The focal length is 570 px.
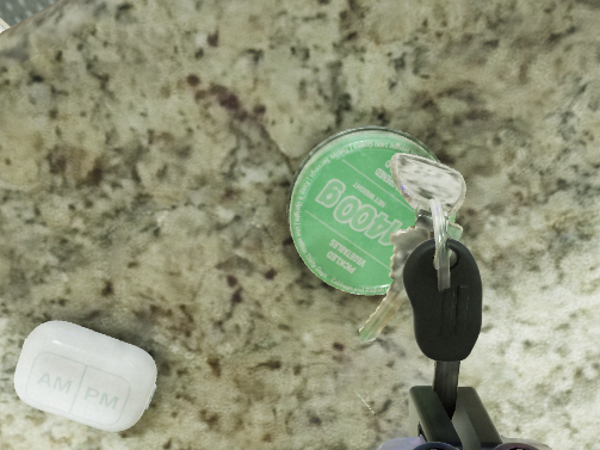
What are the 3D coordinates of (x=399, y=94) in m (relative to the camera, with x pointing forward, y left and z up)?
(0.238, -0.042, 0.054)

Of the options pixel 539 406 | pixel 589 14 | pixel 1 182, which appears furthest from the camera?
pixel 539 406

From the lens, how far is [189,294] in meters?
0.267

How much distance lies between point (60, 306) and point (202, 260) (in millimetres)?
70

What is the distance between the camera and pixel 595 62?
0.761ft

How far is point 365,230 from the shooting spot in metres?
0.239

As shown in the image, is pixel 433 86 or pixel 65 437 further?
pixel 65 437

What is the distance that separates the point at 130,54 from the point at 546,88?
17.1 cm

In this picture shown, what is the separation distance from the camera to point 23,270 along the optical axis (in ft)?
0.872

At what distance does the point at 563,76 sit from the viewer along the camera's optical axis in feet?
0.768

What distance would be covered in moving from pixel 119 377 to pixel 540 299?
0.199 metres

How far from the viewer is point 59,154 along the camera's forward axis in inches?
9.84

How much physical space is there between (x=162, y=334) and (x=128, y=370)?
2.4 centimetres

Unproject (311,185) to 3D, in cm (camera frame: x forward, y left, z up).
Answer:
(23.4, -0.5, 1.6)

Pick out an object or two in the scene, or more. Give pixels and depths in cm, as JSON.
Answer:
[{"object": "keys", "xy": [444, 328], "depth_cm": 14.3}, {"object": "small white case", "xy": [92, 375], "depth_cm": 25.6}]

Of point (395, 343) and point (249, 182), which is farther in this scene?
point (395, 343)

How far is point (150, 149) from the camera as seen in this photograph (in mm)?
248

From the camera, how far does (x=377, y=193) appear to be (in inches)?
9.21
